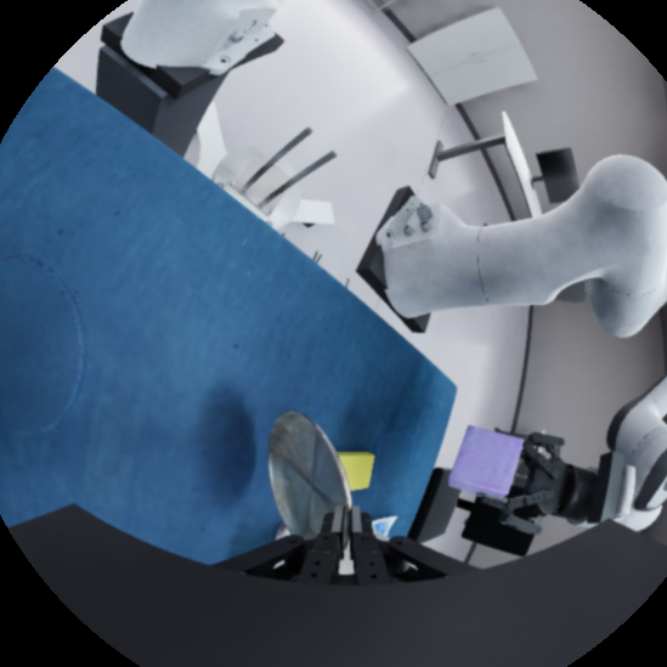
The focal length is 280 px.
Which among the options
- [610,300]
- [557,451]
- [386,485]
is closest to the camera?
[610,300]

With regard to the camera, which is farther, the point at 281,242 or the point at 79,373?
the point at 281,242

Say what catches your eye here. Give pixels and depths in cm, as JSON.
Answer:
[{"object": "purple cube", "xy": [489, 468], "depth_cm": 24.5}]

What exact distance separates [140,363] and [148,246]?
4.21 inches

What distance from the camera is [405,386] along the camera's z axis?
0.464 meters

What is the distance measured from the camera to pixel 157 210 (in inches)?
8.16

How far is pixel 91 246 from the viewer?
0.556 ft

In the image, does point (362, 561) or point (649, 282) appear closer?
point (362, 561)

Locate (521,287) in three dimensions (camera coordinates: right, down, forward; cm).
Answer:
(21.5, -5.3, 26.0)

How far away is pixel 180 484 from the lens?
0.225m

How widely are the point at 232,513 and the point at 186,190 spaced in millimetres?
354

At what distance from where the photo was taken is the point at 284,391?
1.017ft

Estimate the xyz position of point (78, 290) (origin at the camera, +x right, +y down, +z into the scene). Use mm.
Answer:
(-223, -35, 165)

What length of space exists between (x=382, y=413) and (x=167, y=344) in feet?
1.080

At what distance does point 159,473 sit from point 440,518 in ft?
4.808

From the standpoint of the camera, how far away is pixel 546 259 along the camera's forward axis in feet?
0.728

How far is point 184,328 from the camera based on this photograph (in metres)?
0.235

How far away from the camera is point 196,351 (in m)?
0.243
